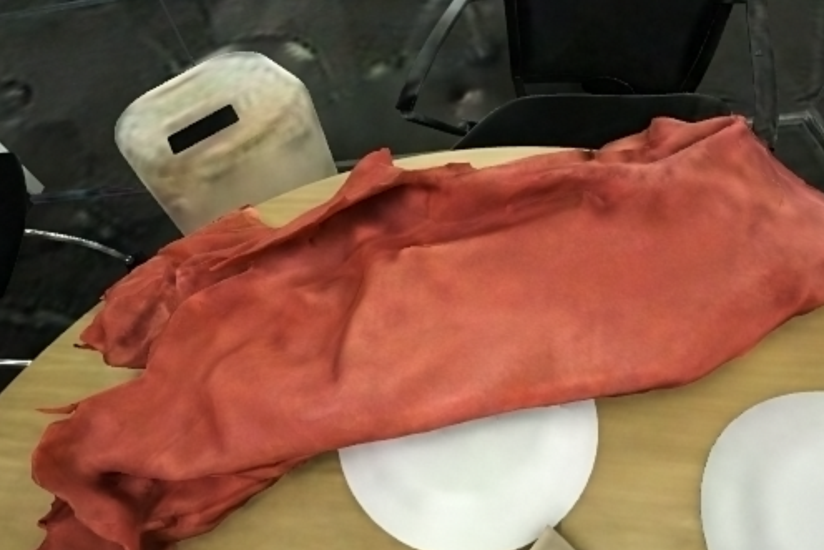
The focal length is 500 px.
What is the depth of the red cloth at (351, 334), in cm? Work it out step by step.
Physical span ≈ 58.9 cm
Edges: (31, 453), (791, 171)
Span in the image = sqrt((791 - 31)^2 + (453 - 171)^2) = 811 px
Distance = focal length * physical span / span in the image = 500 * 58.9 / 811 = 36.3 cm
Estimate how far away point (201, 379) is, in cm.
36.2
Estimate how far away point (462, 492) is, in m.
0.334
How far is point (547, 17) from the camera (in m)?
1.023
